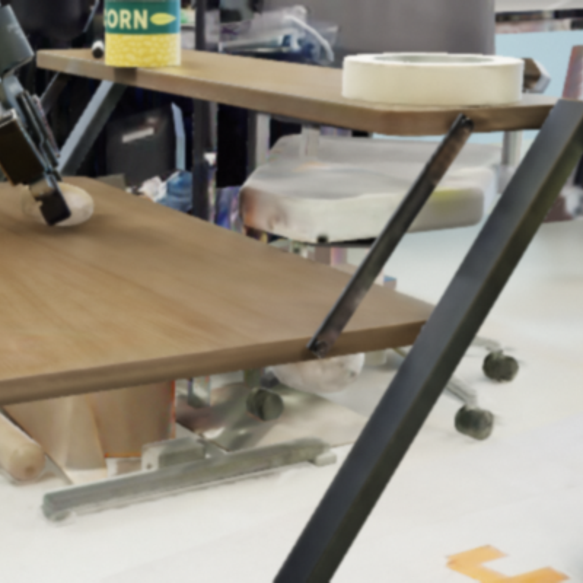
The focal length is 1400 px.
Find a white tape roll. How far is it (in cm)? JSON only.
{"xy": [382, 73], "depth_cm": 85.8}
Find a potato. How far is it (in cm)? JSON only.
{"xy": [77, 207], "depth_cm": 113.7}
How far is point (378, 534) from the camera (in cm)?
226.8
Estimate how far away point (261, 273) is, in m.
0.990
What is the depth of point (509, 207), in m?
0.848
